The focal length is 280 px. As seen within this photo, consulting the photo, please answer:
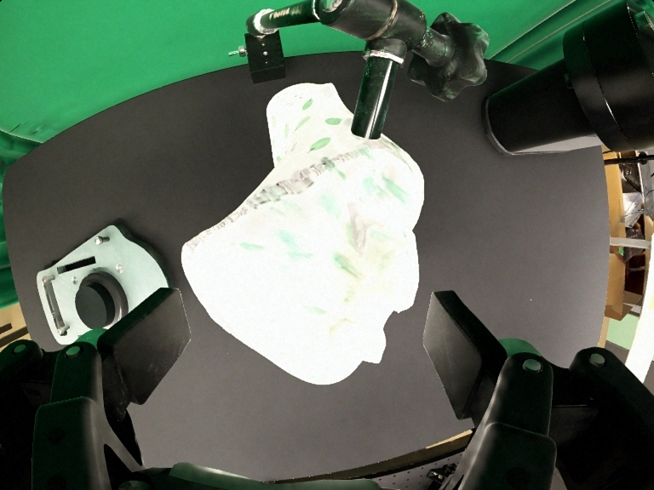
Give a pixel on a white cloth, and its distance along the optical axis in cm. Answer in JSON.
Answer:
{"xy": [331, 310], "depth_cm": 14.6}

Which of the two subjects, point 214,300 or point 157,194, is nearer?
point 214,300

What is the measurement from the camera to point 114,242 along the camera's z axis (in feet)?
0.990

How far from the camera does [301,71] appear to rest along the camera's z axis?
1.077 ft

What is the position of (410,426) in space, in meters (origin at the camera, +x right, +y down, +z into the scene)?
(0.148, 0.321, 0.409)

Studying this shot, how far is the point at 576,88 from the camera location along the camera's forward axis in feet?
0.526

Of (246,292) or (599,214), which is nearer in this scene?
(246,292)

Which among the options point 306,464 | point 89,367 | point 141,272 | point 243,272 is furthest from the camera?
point 306,464

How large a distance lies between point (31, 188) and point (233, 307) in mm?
499

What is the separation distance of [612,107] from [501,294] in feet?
1.110

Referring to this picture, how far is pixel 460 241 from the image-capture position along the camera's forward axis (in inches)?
14.93

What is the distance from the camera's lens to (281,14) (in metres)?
0.177

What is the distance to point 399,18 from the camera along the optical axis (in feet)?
0.385

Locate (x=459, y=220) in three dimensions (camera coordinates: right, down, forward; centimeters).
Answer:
(19.2, -3.5, 37.6)

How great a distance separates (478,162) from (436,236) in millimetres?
135

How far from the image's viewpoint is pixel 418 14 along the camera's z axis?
0.396 ft

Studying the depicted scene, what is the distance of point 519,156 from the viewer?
37.9 cm

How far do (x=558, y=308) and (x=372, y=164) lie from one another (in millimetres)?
550
